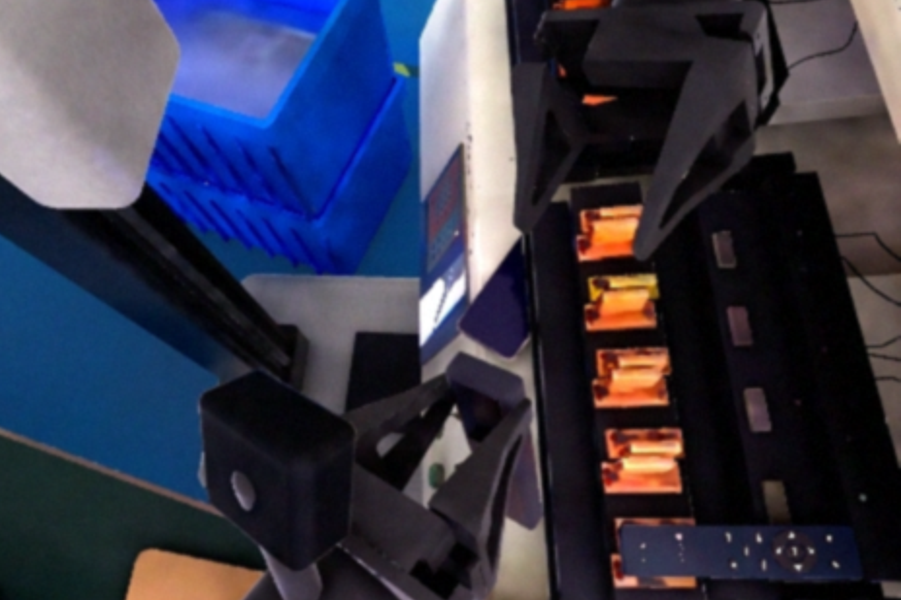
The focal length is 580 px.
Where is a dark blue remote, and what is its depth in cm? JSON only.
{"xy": [834, 548], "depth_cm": 38.9}
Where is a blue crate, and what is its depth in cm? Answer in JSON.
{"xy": [282, 173], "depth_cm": 101.3}
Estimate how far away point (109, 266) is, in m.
0.619
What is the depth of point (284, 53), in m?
1.148
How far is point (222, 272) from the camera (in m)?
0.795
